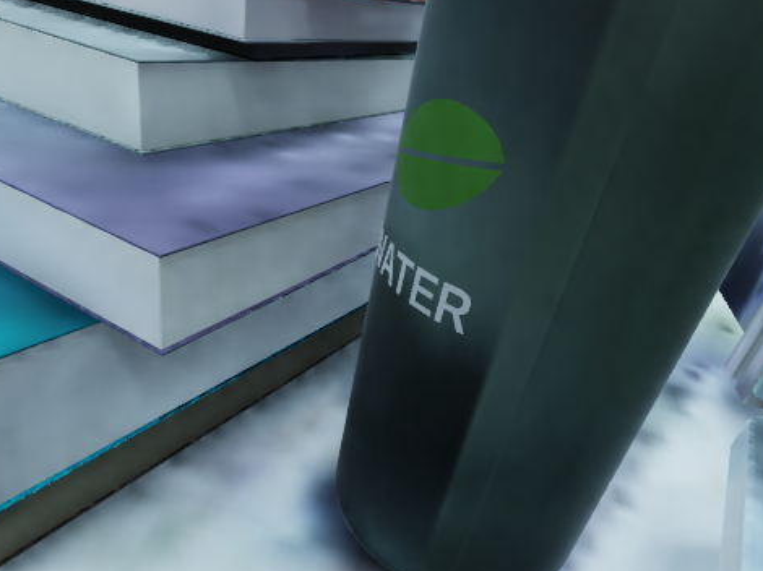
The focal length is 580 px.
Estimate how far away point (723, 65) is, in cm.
8.6
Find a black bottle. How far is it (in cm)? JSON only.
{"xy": [611, 138], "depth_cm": 9.3}
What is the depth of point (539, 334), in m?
0.113
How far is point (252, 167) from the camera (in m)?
0.160
